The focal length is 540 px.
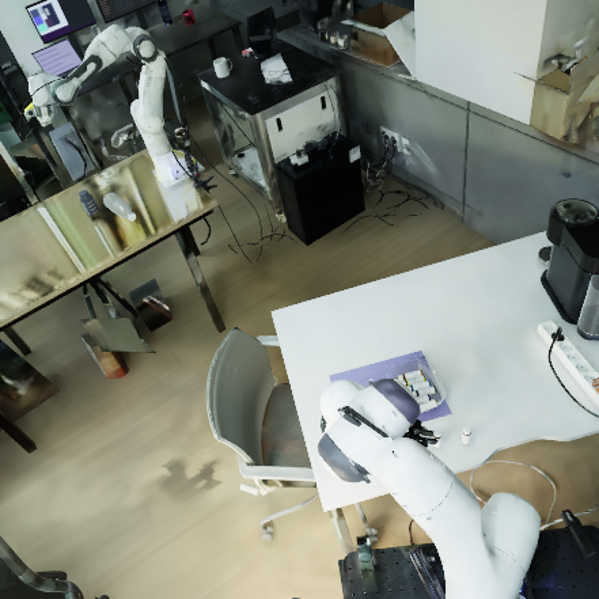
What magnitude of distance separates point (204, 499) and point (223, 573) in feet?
1.100

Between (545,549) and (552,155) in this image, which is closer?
(545,549)

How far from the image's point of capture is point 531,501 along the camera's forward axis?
87.46 inches

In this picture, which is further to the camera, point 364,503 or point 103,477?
point 103,477

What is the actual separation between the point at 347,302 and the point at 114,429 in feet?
4.875

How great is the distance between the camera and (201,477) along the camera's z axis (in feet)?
8.283

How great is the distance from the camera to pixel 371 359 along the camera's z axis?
6.235 ft

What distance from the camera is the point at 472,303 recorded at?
6.523 feet

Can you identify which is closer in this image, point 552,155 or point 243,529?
point 243,529

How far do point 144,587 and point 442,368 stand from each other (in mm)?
1522

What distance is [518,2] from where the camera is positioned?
2257 millimetres

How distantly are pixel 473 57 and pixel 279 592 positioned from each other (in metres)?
2.511

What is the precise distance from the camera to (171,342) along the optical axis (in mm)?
3119

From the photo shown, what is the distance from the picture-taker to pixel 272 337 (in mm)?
2125

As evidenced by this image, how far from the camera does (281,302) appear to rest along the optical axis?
3.184 meters

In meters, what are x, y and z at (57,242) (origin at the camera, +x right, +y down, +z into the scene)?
(-1.173, -0.276, 2.572)

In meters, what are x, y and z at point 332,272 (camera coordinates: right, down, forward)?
(0.192, -0.164, 3.277)
